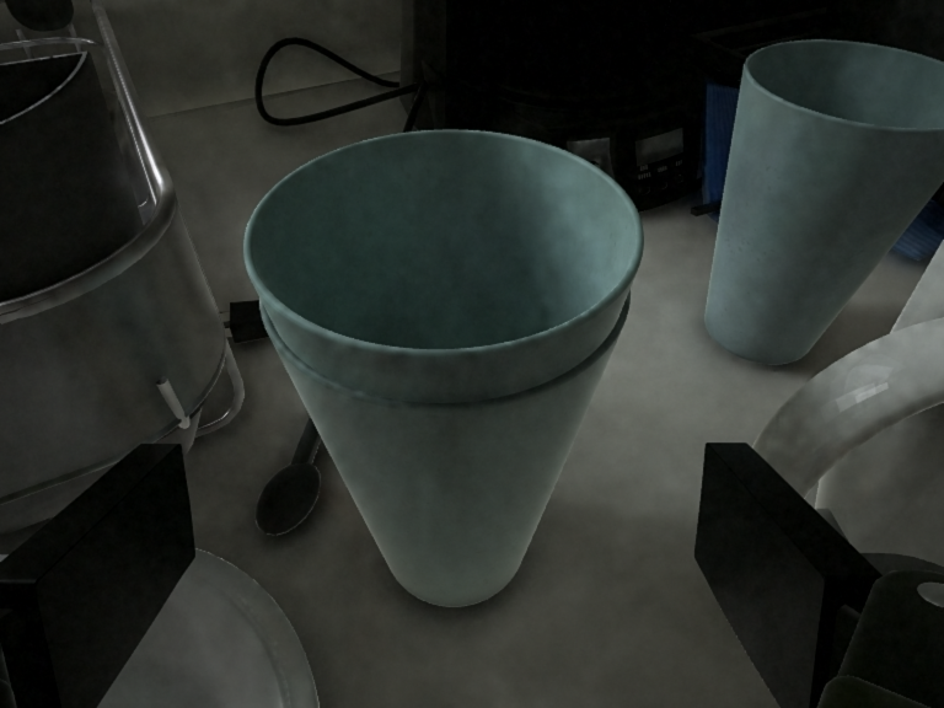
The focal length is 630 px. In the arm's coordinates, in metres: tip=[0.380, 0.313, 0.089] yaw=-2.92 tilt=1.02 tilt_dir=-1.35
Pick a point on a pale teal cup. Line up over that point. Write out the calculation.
Pale teal cup: at (473, 500)
Going straight down, the gripper lands at: (459, 694)
Error right in the picture ≈ 0.004 m
Error up in the picture ≈ 0.017 m
Picture right, in the arm's axes = (cos(yaw), sin(yaw)) = (cos(-2.92), sin(-2.92)) = (-0.976, -0.220)
Picture up, in the arm's axes = (-sin(yaw), cos(yaw)) = (0.220, -0.976)
Move = error right * picture right + error up * picture up = 0.004 * (-0.976, -0.220) + 0.017 * (0.220, -0.976) = (0.000, -0.017) m
New position = tip + move = (0.380, 0.313) + (0.000, -0.017) = (0.380, 0.296) m
Distance to move = sqrt(0.000^2 + (-0.017)^2) = 0.017 m
Lined up before moving (within 0.02 m)? 0.017 < 0.02, so yes
